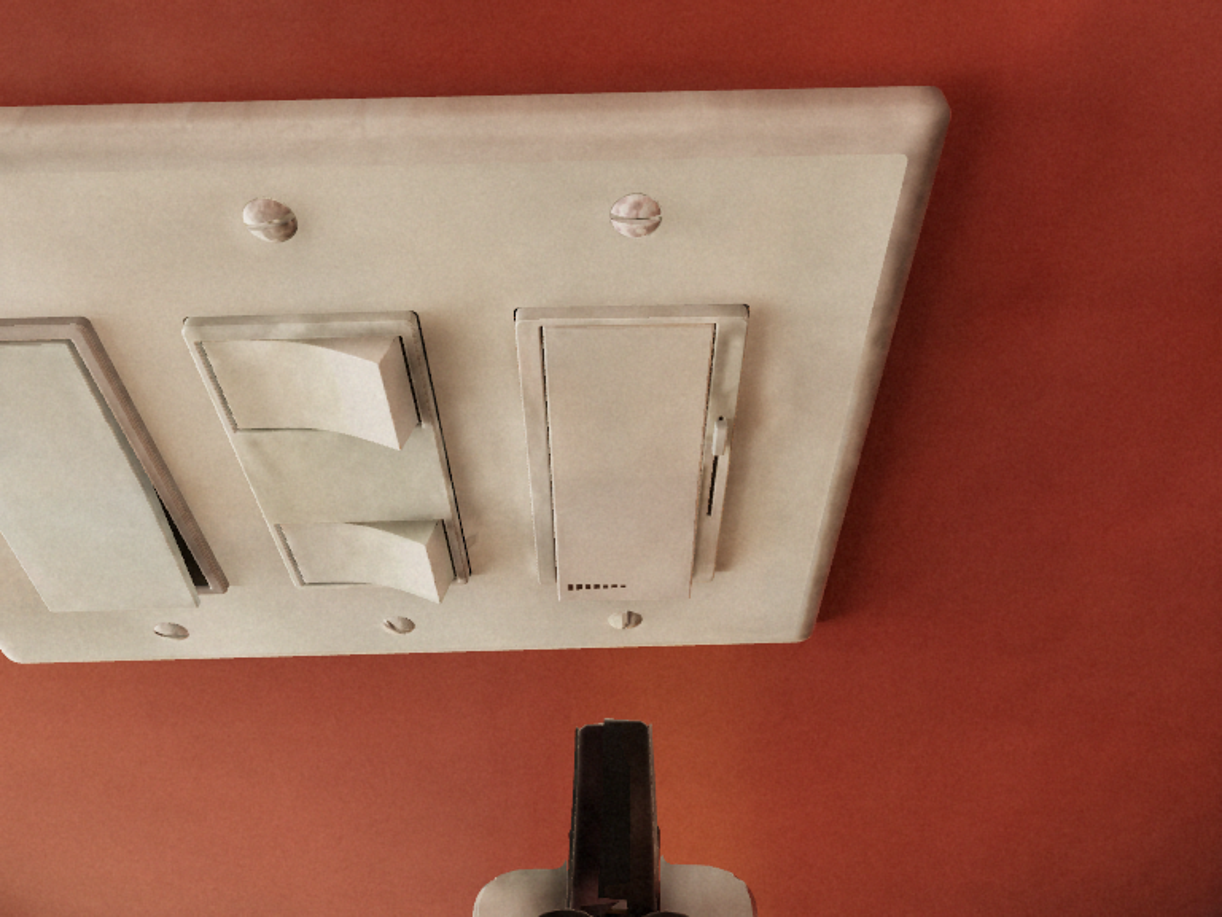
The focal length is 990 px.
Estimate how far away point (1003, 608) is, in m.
0.21
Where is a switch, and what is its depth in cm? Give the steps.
Position in the image: (288, 374)
Edges: (226, 397), (411, 392)
Apparent size = sqrt((411 - 226)^2 + (397 - 392)^2) = 185 px
True size: about 2.8 cm
Depth = focal length * true size / apparent size = 990 * 2.8 / 185 = 15.0 cm
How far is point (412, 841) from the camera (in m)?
0.30
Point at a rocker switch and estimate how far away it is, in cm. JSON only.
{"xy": [78, 446], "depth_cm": 15.3}
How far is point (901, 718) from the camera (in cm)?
24.9
